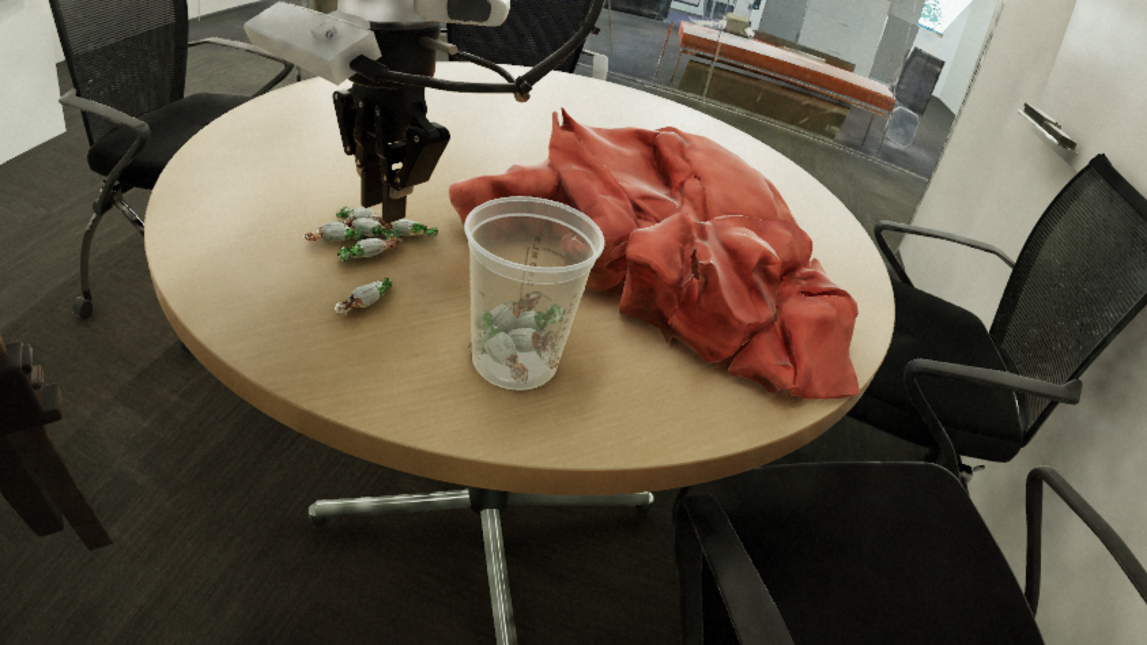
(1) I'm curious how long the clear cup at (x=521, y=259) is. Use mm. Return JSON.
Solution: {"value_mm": 134}
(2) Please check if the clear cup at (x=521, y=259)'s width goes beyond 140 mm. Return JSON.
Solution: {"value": false}
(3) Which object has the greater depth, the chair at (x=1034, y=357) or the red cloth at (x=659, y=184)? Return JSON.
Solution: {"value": "chair"}
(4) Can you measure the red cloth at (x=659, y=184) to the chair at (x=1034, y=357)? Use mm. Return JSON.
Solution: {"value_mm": 915}
